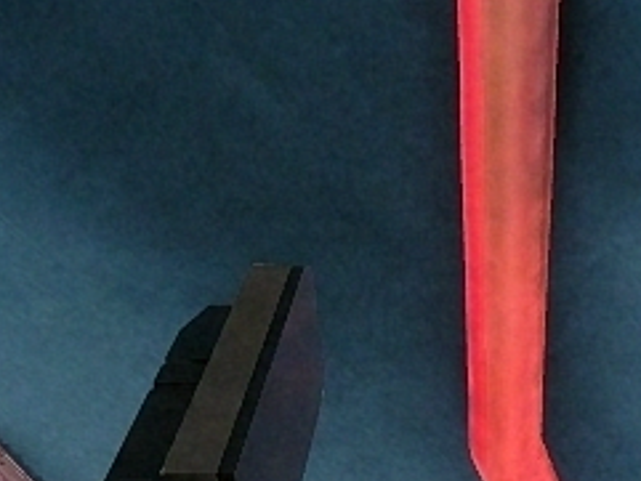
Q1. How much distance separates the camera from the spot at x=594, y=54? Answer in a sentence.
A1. The spot at x=594, y=54 lies at roughly 12.1 cm from the camera.

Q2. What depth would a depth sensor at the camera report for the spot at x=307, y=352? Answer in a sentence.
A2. Looking through the camera, the spot at x=307, y=352 is about 10.9 cm away.

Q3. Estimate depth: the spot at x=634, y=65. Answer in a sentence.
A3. The distance between the lens and the spot at x=634, y=65 is 12.1 cm.

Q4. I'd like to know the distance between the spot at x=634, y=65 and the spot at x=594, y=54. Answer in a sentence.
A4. Measured point to point, the spot at x=634, y=65 and the spot at x=594, y=54 are 0.6 cm apart.

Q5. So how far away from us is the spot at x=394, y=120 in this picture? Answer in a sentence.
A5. From the look of it, the spot at x=394, y=120 is 13.2 cm from the camera.

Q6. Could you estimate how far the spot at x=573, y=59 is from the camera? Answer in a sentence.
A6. Along the camera's viewing axis, the spot at x=573, y=59 is 12.2 cm out.

